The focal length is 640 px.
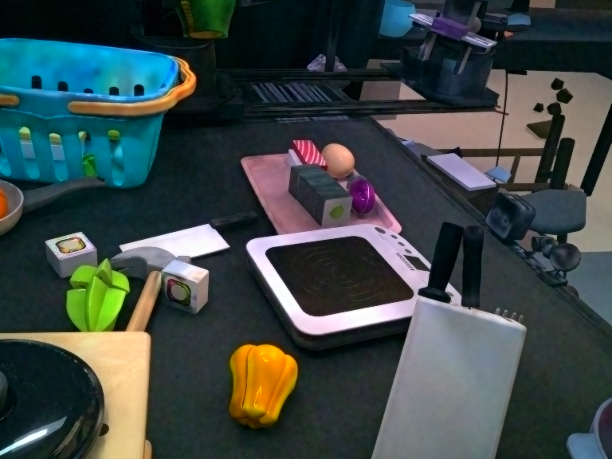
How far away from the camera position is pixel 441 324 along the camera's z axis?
0.41m

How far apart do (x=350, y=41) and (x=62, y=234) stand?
2.515 ft

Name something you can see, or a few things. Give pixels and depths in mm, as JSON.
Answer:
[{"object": "toy cooker", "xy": [374, 285], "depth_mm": 599}, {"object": "toy basket", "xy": [163, 74], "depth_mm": 819}, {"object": "toy star fruit", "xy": [99, 315], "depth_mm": 530}]

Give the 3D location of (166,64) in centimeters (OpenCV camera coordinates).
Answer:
(-17.7, -21.1, 81.3)

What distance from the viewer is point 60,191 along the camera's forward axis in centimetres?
68.8

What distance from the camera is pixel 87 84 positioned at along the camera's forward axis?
0.83 m

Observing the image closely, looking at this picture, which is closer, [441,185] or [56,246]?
[56,246]

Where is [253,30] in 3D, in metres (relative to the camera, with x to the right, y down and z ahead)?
(-0.096, -0.367, 1.179)

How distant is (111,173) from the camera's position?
745mm

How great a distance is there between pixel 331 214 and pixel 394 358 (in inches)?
8.69

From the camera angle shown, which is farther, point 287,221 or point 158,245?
point 287,221

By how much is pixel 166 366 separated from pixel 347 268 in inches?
7.74

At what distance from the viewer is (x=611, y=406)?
0.47 metres

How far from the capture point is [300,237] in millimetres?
658

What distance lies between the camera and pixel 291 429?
484mm

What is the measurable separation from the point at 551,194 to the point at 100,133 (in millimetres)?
943

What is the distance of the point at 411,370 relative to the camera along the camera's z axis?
0.41 m

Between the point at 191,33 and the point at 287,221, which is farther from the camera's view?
the point at 287,221
